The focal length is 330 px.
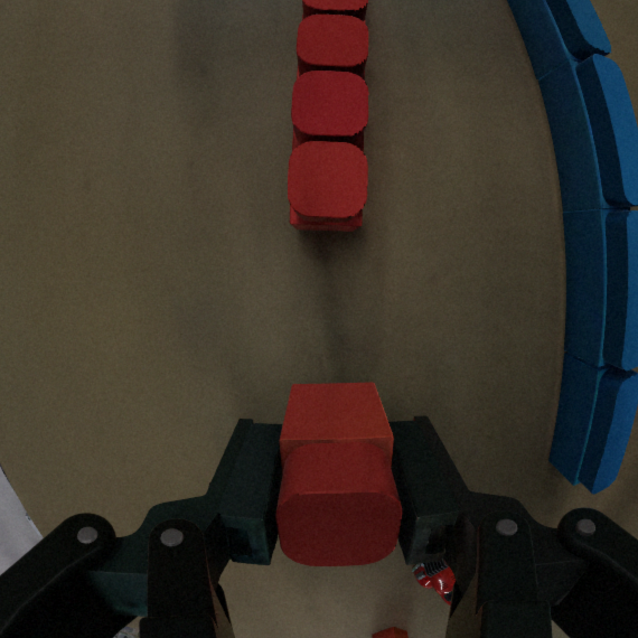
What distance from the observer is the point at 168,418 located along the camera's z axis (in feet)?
0.649

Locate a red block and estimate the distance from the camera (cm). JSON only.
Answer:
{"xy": [348, 512], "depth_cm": 6.5}

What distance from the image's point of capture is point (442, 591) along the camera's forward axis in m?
0.202

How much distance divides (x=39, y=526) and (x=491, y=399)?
495mm

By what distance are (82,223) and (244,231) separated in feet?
0.379

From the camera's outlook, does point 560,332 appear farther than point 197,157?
Yes

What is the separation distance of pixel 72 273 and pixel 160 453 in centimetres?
14.0

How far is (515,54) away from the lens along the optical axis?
5.68 inches

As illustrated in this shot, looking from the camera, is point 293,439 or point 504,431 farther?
point 504,431

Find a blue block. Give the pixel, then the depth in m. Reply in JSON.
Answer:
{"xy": [588, 180], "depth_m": 0.136}

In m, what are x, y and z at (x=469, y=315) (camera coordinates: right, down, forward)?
(0.090, -0.002, 0.182)

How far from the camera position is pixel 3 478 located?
0.300 metres

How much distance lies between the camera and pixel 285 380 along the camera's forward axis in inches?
7.52

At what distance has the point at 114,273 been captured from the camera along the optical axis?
17.8 cm

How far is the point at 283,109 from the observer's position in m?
0.158

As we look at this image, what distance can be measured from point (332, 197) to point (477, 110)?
0.130 m

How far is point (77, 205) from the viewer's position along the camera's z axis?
6.62 inches

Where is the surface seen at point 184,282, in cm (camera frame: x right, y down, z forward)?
(-7.8, -2.1, 17.9)

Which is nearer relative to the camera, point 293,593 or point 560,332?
point 560,332
